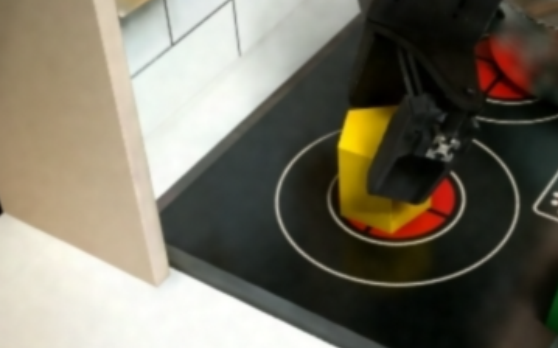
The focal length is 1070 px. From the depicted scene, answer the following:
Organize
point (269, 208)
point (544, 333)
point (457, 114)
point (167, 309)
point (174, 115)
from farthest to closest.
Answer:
point (174, 115), point (269, 208), point (167, 309), point (544, 333), point (457, 114)

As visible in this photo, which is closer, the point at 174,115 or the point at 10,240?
the point at 10,240

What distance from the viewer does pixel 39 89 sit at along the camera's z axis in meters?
0.407

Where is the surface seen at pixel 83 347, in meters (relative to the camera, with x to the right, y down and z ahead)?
(-0.078, 0.069, 0.426)

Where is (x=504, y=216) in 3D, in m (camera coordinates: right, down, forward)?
(0.097, 0.018, 0.459)

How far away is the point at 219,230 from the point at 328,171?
0.196 feet

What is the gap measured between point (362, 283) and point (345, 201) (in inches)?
1.60

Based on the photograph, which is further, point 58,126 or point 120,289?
point 120,289

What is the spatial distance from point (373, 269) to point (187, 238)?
82mm

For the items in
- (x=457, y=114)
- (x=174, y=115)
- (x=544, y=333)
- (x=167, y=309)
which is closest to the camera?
(x=457, y=114)

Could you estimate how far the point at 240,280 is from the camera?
442 millimetres

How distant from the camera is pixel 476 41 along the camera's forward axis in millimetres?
401

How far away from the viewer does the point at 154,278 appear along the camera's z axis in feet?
1.454

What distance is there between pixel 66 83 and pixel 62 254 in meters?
0.101

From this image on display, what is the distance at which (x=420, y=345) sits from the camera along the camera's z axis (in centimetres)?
40.9

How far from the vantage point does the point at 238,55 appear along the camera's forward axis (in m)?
0.566

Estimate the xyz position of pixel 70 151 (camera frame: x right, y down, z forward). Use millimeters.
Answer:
(-81, -9, 421)

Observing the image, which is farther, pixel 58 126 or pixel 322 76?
pixel 322 76

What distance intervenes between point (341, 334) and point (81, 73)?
14.1cm

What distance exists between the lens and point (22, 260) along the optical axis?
465mm

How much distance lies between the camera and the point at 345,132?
44.6 centimetres

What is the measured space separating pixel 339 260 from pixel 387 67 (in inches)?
3.32

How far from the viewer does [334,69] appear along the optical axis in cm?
54.7
